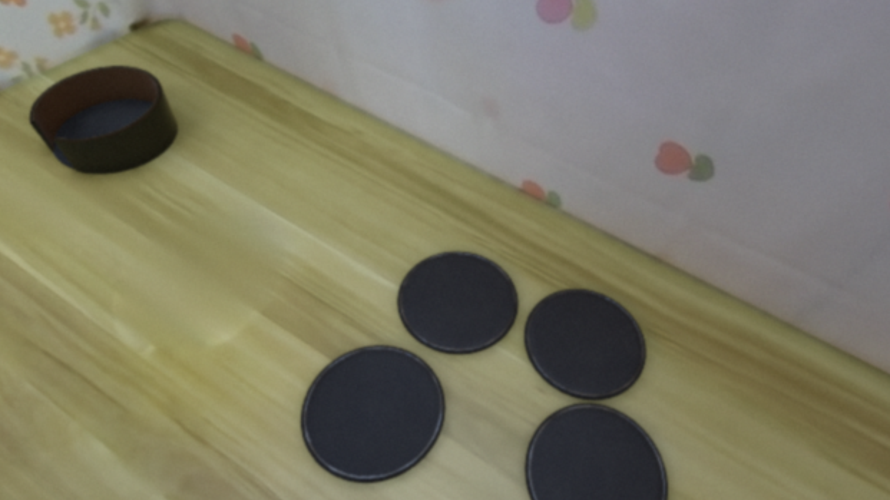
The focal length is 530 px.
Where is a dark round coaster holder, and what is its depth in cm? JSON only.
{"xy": [113, 136], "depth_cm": 51.0}
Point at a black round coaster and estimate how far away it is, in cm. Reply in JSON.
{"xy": [373, 413], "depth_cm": 41.3}
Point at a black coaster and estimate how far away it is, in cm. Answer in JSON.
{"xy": [589, 486], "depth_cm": 39.8}
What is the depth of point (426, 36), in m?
0.513
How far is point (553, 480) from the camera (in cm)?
39.8
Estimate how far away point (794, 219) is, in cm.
44.2
